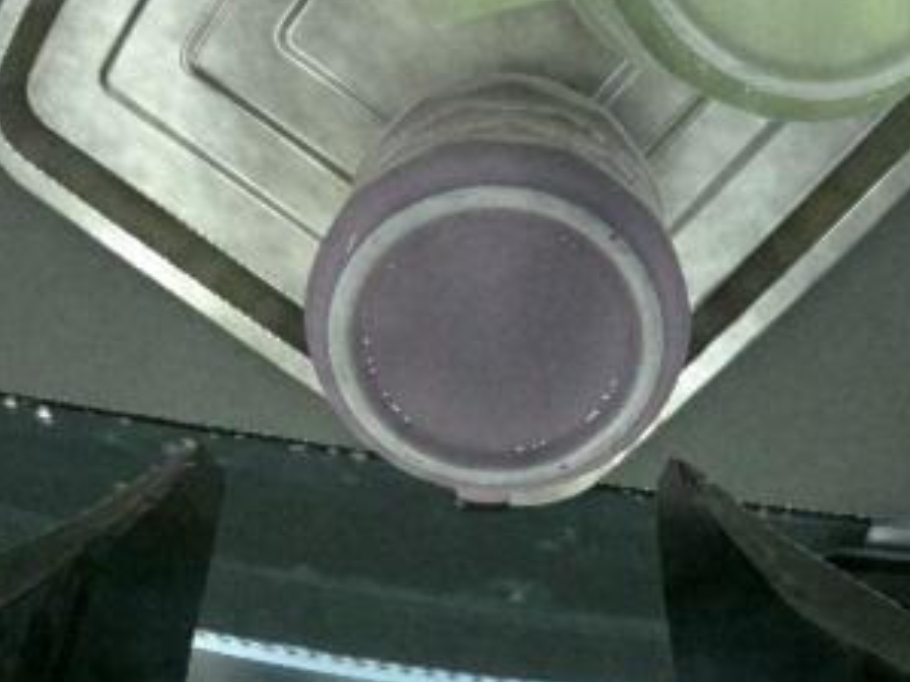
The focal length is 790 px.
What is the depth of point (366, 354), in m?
0.165
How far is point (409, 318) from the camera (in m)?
0.161
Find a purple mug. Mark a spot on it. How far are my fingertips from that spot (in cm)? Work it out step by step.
Where the fingertips would meet: at (438, 438), depth ≈ 13.6 cm
Purple mug: at (552, 254), depth ≈ 15.1 cm
Forward = object depth - fingertip depth = 15.1 - 13.6 = 1.5 cm
Right of the fingertips ≈ 2.1 cm
Down from the fingertips ≈ -3.5 cm
Total distance = √(forward² + right² + down²) = √(1.5² + 2.1² + (-3.5)²) = 4.3 cm
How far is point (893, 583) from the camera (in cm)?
28.2
